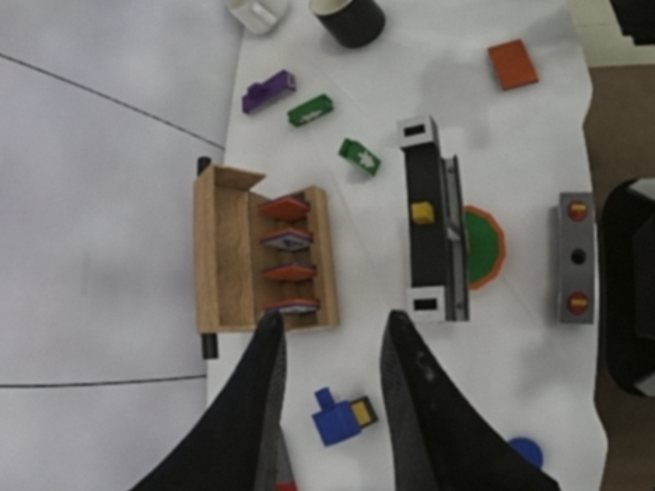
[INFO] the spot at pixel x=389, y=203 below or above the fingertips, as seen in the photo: Above.
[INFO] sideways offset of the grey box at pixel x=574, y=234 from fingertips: 25.1 centimeters right.
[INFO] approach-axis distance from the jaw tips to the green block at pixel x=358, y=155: 37.2 centimeters.
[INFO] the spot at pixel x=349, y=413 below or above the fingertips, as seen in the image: Below.
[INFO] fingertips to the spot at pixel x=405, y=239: 38.3 centimeters.
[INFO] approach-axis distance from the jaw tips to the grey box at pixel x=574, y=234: 20.4 centimeters.
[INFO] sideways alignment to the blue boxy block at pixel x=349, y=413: 3.1 centimeters right.
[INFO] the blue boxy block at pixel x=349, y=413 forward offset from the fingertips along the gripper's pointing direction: 15.2 centimeters.
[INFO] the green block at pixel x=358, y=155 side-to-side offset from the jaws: 4.6 centimeters right.
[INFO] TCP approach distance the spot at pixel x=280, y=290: 32.6 centimeters.
